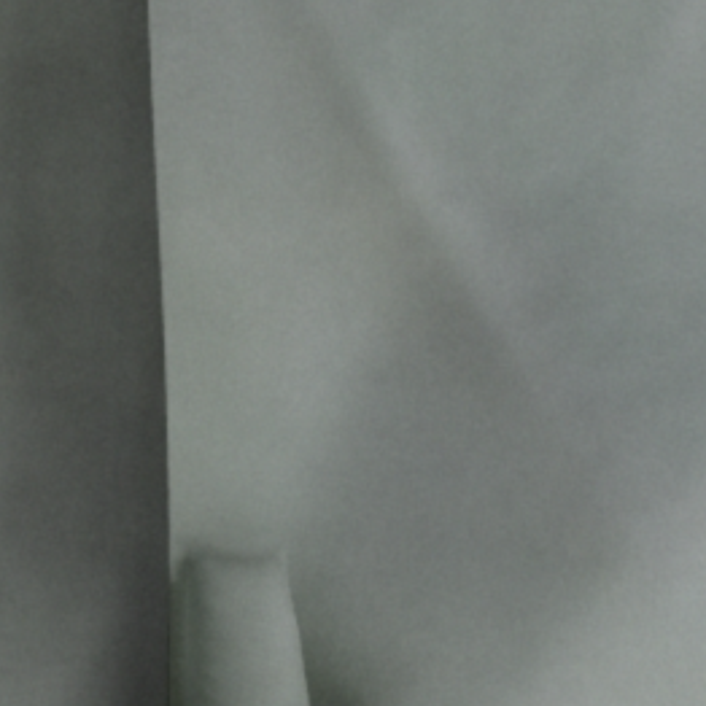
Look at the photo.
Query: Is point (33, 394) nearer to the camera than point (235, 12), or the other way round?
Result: point (235, 12)
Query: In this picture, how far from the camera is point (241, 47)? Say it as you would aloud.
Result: ninety-four millimetres
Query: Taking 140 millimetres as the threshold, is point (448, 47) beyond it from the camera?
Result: no
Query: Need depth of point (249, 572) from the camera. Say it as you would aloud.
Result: ninety-nine millimetres
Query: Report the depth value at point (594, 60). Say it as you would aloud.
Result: ninety-five millimetres
